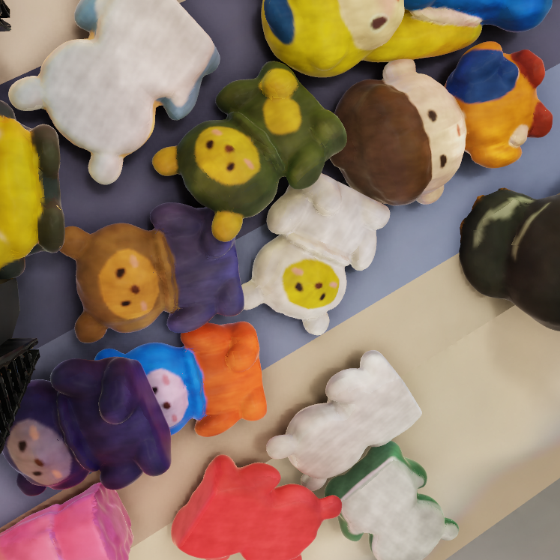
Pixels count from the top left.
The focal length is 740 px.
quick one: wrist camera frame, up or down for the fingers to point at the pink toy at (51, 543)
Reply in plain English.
It has to go down to point at the pink toy at (51, 543).
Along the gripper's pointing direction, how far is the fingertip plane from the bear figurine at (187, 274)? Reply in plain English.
4.1 cm in the pointing direction.
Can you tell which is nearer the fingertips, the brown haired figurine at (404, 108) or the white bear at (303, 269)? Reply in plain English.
the white bear
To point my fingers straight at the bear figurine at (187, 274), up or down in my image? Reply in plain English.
Direction: down.
